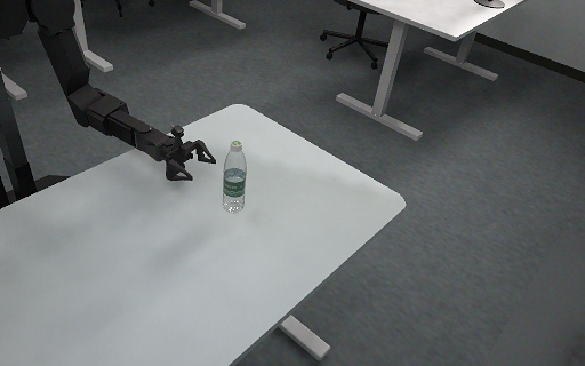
Quick check: width of the clear water bottle seen at (x=234, y=160), in metres? Tell me briefly. Answer: Roughly 0.06 m.
Give me the range from the camera to the clear water bottle seen at (x=234, y=160). Report lengths in metres. Tell me briefly. Answer: Approximately 1.28 m.
